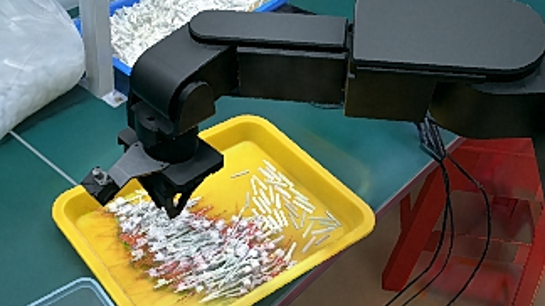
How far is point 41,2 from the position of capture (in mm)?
1011

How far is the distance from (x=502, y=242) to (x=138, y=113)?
1.18m

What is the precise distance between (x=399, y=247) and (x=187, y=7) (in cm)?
85.3

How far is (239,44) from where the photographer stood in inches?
25.49

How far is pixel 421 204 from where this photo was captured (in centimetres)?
158.1

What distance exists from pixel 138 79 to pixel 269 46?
0.13 metres

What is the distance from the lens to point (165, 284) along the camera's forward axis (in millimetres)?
792

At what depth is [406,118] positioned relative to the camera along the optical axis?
674 millimetres

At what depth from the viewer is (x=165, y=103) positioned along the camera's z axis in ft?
2.07

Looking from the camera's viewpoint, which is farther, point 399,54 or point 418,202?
point 418,202

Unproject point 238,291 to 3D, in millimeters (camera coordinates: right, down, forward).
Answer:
(-40, 161, 797)

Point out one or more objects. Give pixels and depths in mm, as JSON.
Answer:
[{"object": "clear plastic box", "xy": [81, 298], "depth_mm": 720}, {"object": "yellow tray", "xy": [248, 142], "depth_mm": 986}]

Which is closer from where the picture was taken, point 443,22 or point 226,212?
point 443,22

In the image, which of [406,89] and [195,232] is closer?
[406,89]

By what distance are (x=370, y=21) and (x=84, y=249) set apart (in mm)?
408

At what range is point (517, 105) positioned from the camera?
2.049 feet

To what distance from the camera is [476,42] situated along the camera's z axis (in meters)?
0.61

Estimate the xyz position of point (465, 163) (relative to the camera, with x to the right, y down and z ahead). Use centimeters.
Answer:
(40.6, 2.4, 150.2)
